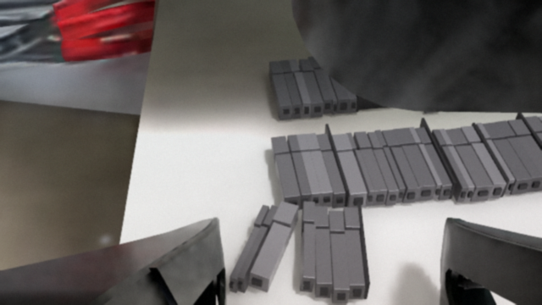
Prompt: Is point <355, 250> more remote from the camera than the red-handled pliers at <55, 40>?
Response: no

Prompt: Tell me how much more distant the grey rectangular bar at <306, 255> is than point <149, 294>.
Response: Around 0.070 m deeper.

Prompt: How much distance lies between point <362, 158> and the red-handled pliers at <55, 40>, point to point?
Response: Roughly 0.292 m in a straight line.

Prompt: Quick one: depth of point <445, 298>?
Response: I'd estimate 0.119 m.

